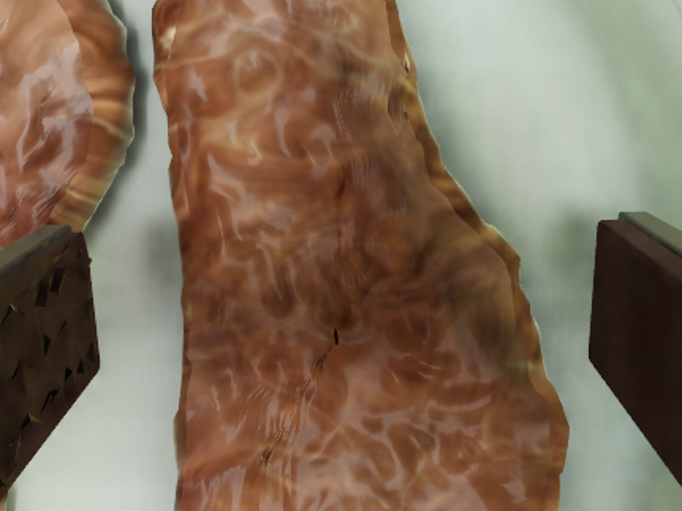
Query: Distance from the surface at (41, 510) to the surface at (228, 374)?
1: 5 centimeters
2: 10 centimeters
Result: 1
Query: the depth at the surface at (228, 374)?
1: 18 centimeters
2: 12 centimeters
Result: 2
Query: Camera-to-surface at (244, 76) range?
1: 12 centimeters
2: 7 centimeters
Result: 1
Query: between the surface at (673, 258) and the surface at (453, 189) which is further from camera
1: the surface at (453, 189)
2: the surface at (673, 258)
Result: 1
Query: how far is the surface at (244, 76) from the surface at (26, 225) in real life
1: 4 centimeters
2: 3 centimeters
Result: 1
